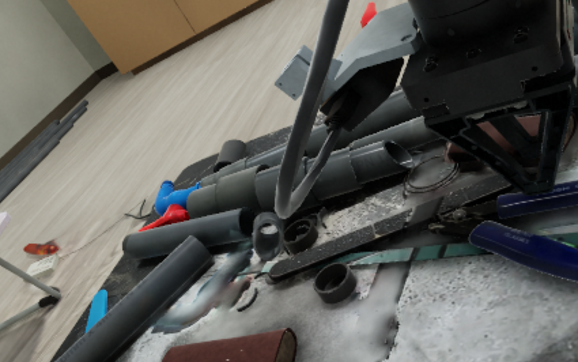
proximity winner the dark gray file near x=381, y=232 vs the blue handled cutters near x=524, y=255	The blue handled cutters
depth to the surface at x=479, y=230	313 mm
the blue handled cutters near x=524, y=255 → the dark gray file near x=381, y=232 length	105 mm
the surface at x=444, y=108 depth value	263 mm
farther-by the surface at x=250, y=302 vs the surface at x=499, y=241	91 mm
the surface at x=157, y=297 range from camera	441 mm
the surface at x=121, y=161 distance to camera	1908 mm
